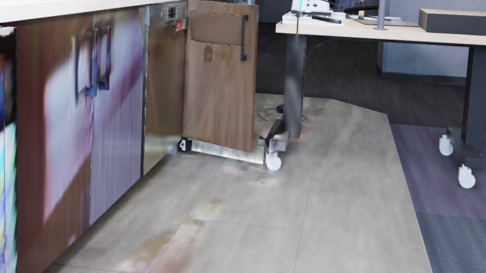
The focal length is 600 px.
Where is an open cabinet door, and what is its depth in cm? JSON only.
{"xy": [208, 123], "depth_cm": 305.2}
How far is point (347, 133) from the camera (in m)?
3.816
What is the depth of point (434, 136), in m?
3.863
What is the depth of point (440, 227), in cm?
242.6
